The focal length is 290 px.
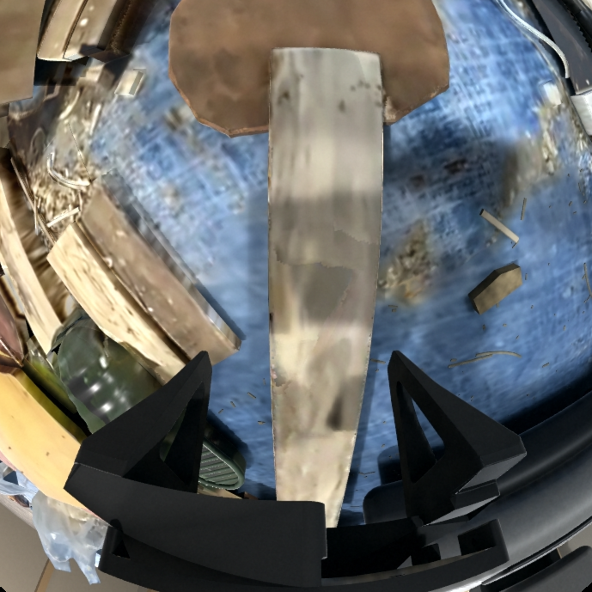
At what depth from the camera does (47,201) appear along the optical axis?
0.608 feet

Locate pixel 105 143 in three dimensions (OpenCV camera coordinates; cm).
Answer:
(-15.3, -12.0, 17.5)

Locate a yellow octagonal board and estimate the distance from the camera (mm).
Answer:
[15,415], 199 mm

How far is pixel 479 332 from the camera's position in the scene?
0.246 m

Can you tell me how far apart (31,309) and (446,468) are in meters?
0.337

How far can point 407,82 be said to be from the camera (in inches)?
5.38

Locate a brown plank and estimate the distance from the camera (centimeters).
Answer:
(131, 241), 19.6 centimeters

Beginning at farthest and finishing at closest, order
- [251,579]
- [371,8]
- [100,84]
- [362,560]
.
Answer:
1. [100,84]
2. [371,8]
3. [362,560]
4. [251,579]

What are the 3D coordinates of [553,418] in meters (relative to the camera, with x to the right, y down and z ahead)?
(0.330, 0.163, 0.246)

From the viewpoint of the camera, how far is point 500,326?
0.244 meters

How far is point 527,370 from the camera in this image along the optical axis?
0.895 feet

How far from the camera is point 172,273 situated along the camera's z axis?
20.7 cm

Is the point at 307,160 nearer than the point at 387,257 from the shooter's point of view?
Yes

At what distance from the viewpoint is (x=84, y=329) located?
219 millimetres

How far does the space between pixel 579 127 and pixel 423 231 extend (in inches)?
8.75

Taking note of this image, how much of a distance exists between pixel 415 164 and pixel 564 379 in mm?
394

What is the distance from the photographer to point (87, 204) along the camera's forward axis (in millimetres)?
183

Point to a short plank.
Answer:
(111, 316)

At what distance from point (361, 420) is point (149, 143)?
1.081ft

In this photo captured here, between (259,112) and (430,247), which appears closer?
(259,112)
